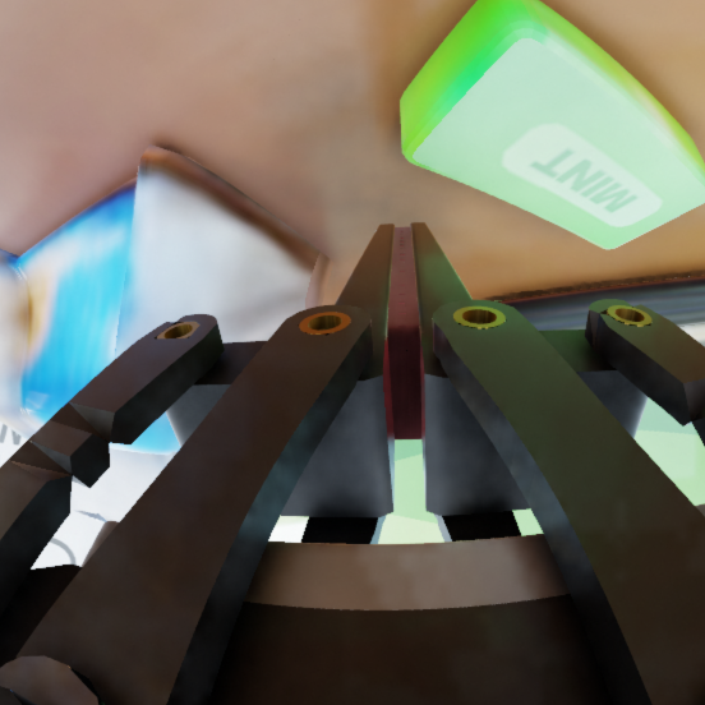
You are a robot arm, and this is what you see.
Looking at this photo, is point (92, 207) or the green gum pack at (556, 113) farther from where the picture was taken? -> Point (92, 207)
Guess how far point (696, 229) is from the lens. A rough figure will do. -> 0.13 m
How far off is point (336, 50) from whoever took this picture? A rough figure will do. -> 0.08 m
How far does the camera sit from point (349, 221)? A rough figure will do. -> 0.15 m
